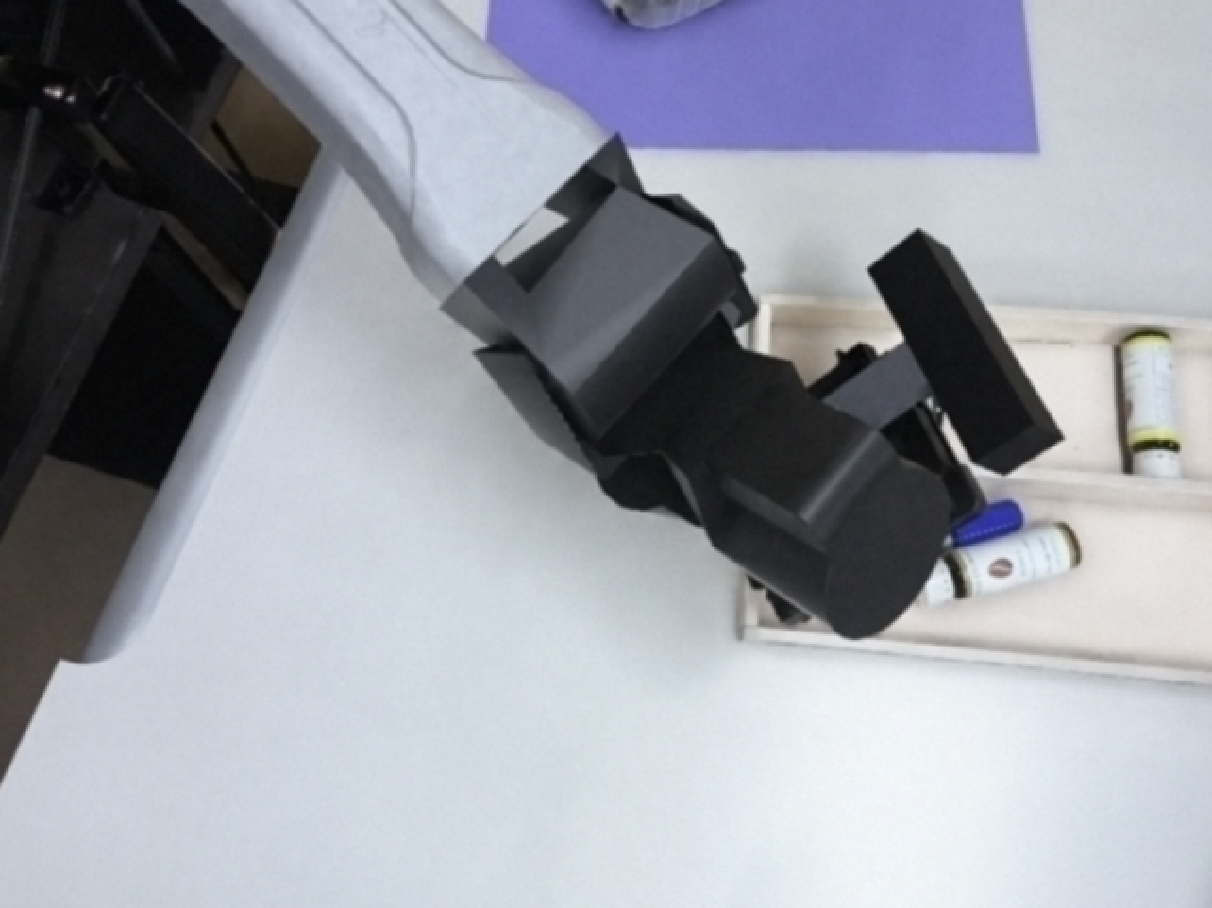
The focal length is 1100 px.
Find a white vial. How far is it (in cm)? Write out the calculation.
Position in the image: (965, 571)
Opposite edges: (951, 576), (1077, 542)
Size in the image = sqrt((1077 - 951)^2 + (576 - 542)^2) = 131 px
Real size: about 6.4 cm
Distance from the camera = focal length * real size / size in the image = 1100 * 6.4 / 131 = 53.7 cm
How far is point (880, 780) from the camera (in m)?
0.519
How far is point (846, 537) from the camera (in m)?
0.315
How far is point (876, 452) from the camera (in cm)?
31.4
